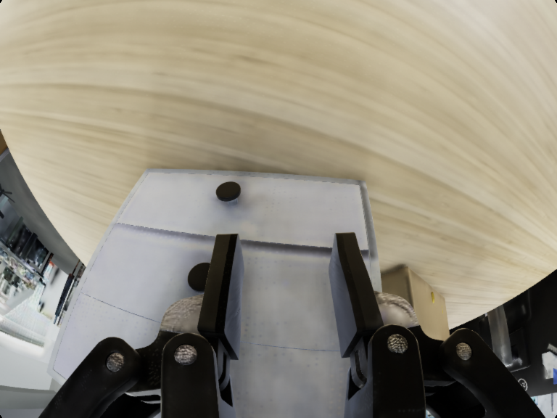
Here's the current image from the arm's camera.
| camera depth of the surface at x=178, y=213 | 0.14 metres |
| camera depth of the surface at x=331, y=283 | 0.09 metres |
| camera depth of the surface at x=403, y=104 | 0.11 metres |
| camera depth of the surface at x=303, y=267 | 0.11 metres |
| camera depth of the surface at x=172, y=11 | 0.08 metres |
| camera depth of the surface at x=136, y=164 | 0.17 metres |
